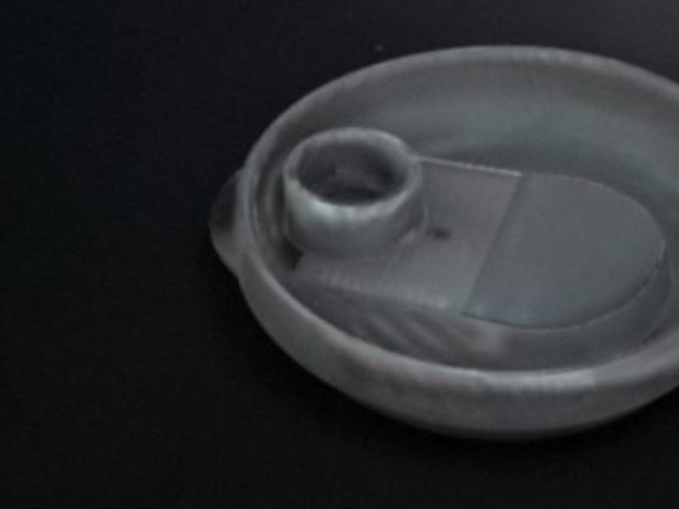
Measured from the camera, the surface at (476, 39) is 55.4 centimetres away.
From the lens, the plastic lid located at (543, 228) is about 49.3 centimetres away.
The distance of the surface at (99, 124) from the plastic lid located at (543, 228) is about 9.2 centimetres.
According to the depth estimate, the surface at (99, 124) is 54.0 centimetres from the camera.
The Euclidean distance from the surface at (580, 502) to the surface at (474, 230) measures 5.7 centimetres.
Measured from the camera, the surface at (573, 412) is 45.6 centimetres away.
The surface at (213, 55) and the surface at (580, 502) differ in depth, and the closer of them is the surface at (580, 502).
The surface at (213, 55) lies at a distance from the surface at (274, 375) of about 9.0 centimetres.
